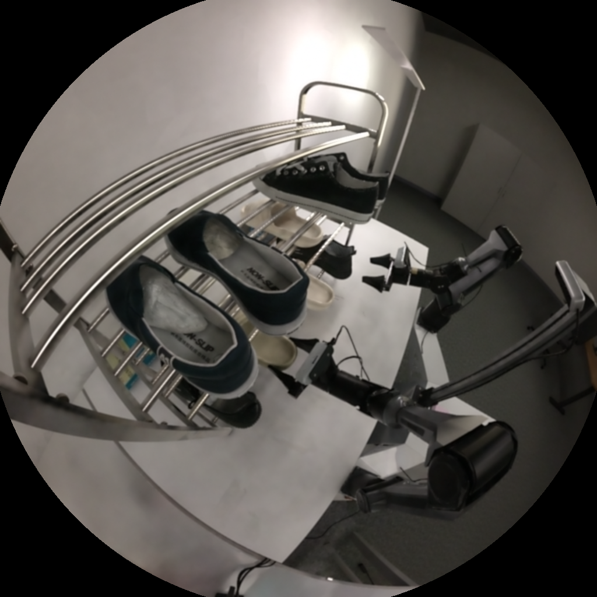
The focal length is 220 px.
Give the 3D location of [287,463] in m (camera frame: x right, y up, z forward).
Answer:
(-0.028, -0.405, 0.421)

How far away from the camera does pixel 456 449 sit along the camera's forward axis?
0.418 feet

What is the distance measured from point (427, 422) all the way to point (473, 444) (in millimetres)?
76

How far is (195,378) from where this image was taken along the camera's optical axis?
15.1cm

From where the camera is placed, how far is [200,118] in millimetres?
411

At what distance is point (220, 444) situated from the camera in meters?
0.429

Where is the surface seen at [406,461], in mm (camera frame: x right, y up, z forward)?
(330, -498, 466)

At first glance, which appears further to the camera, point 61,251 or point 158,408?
point 158,408

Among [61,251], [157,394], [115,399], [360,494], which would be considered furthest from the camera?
[115,399]

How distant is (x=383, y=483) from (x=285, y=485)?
9.37 inches

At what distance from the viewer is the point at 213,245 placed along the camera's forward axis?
0.241m

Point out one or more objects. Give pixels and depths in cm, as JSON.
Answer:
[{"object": "navy blue slip-on shoe", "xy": [231, 368], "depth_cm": 14.1}, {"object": "silver metal shoe rack", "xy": [141, 431], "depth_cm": 12.7}, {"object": "black canvas shoe", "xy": [323, 193], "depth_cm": 35.3}]

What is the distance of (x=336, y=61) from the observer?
0.616 meters

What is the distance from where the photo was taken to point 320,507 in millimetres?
352

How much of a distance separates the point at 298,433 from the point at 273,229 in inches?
20.74

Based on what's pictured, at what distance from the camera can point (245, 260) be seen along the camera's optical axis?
0.859 feet

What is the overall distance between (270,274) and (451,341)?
1.911m

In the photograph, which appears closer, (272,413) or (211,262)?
(211,262)
